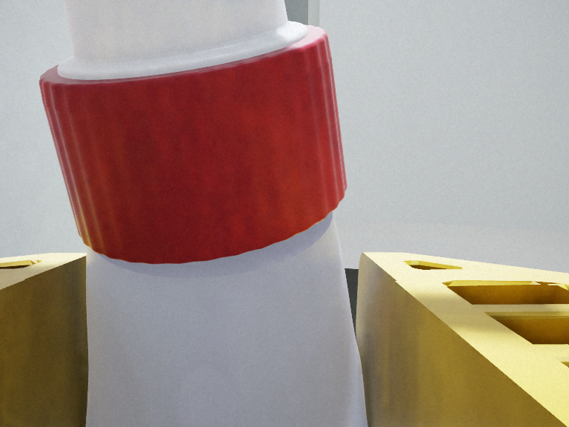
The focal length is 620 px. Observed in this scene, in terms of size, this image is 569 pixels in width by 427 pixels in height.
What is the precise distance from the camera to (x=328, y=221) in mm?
69

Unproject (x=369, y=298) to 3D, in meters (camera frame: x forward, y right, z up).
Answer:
(0.074, 0.010, -0.010)

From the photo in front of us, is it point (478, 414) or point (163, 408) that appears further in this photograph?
point (163, 408)

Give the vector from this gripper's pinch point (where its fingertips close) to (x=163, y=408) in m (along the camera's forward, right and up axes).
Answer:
(-0.017, -0.005, -0.010)

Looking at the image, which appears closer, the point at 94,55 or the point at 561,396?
the point at 561,396

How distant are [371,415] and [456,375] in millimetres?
36

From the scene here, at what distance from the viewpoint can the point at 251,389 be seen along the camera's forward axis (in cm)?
6.4

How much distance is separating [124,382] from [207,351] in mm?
11

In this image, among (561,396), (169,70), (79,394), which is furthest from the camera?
(79,394)

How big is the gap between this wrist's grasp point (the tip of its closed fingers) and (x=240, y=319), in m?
0.021

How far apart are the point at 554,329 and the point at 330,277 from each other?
0.088ft

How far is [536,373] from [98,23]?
45 mm

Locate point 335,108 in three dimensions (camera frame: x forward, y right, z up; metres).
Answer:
(0.065, 0.005, 0.011)

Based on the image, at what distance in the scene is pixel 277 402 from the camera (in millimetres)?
66

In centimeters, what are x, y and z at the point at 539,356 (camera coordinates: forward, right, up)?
(3.6, 1.5, -0.8)

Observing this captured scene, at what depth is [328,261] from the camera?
68mm

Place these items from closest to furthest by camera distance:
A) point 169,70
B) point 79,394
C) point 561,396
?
point 561,396 → point 169,70 → point 79,394

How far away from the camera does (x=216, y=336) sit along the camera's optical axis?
0.202 ft

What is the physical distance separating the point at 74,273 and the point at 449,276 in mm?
42

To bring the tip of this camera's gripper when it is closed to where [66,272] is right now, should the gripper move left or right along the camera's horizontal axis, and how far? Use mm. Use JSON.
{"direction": "left", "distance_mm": 17}

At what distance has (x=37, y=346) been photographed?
62 mm

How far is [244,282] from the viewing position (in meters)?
0.061

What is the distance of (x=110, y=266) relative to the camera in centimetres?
6.3

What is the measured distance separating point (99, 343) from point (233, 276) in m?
0.019

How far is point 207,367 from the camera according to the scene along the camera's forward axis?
0.206ft

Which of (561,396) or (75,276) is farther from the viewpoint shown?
(75,276)
